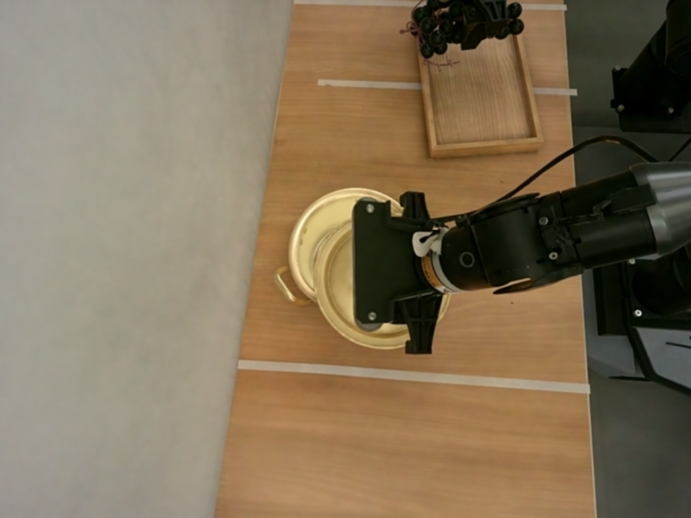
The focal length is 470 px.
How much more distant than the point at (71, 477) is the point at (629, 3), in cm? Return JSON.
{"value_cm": 78.5}
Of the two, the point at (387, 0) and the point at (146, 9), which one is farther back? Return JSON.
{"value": "point at (387, 0)"}
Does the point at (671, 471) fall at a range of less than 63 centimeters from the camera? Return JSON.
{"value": false}
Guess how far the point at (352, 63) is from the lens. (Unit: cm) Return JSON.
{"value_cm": 75.8}
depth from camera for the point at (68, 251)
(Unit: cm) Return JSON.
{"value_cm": 27.1}
